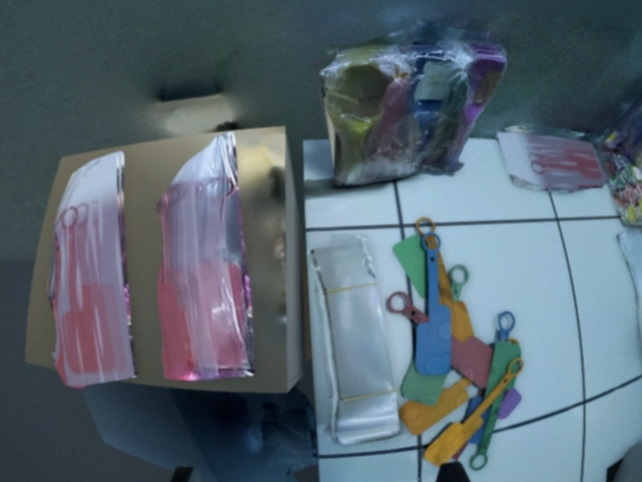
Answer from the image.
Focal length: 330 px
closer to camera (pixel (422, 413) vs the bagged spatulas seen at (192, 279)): The bagged spatulas seen at (192, 279)
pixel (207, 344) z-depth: 31.1 centimeters
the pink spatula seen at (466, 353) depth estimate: 44.1 centimeters
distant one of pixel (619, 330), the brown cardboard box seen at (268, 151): Pixel (619, 330)
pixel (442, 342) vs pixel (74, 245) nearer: Pixel (74, 245)
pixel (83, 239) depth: 34.2 centimeters
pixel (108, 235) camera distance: 34.3 centimeters
